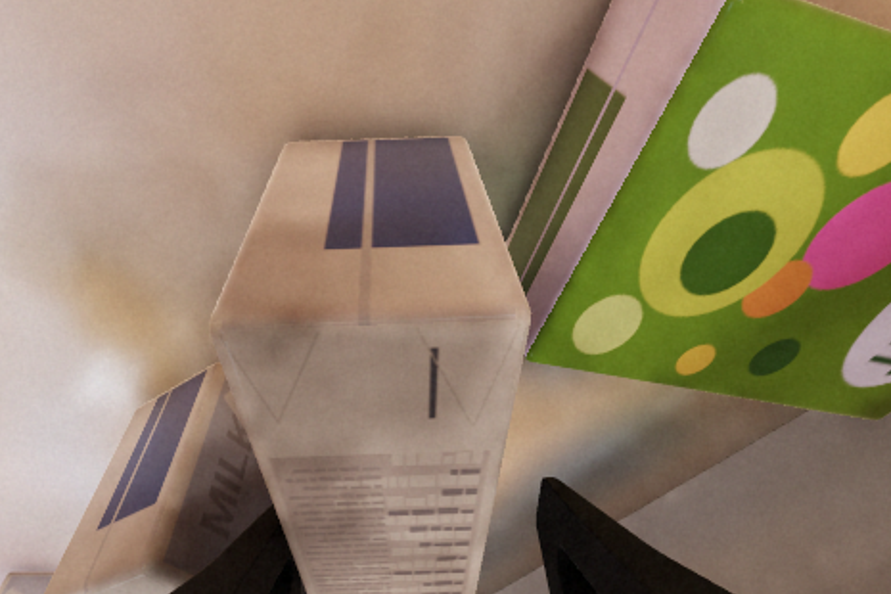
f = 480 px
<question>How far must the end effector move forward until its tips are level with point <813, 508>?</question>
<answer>Point <813, 508> is 3.1 cm ahead.</answer>
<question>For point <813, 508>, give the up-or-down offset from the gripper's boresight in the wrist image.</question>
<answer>Should be 3.2 cm down.</answer>
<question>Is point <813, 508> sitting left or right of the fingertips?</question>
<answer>Right, judging by the image.</answer>
